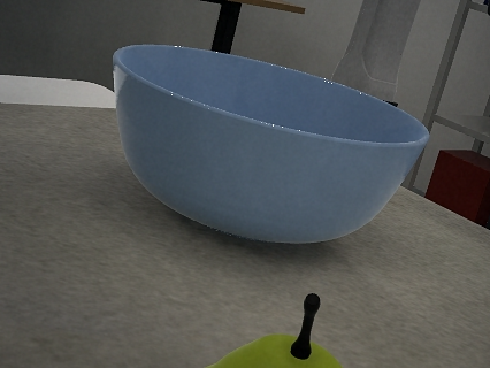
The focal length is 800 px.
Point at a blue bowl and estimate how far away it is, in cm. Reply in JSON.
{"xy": [215, 129], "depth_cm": 41.1}
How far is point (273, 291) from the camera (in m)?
0.422
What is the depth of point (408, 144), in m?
0.448
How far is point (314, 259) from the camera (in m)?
0.480
